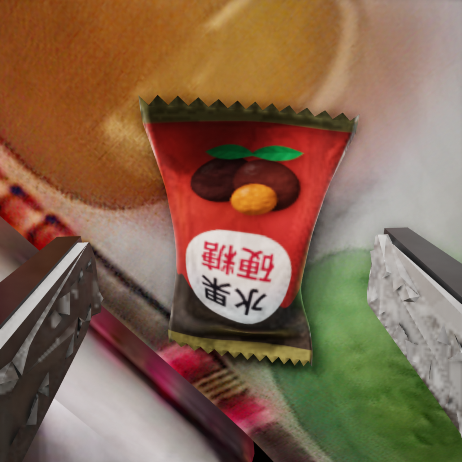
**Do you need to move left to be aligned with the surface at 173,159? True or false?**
True.

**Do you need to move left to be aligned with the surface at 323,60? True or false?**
False.

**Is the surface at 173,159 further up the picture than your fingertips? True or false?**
True.

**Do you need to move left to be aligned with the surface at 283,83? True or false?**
False.

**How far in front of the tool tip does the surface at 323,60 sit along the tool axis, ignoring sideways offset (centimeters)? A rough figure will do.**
2 cm.

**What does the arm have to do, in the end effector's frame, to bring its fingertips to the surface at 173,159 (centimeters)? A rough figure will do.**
Left: 1 cm, then up: 2 cm, then forward: 1 cm.

